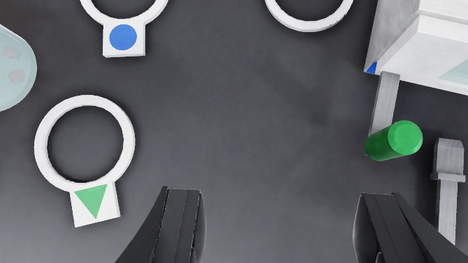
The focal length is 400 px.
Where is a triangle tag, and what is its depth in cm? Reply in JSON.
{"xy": [96, 193], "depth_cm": 24.4}
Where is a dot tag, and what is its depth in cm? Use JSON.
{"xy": [118, 41], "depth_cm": 26.1}
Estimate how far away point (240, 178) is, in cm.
25.1
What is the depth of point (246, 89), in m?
0.261
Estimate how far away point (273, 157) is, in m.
0.253
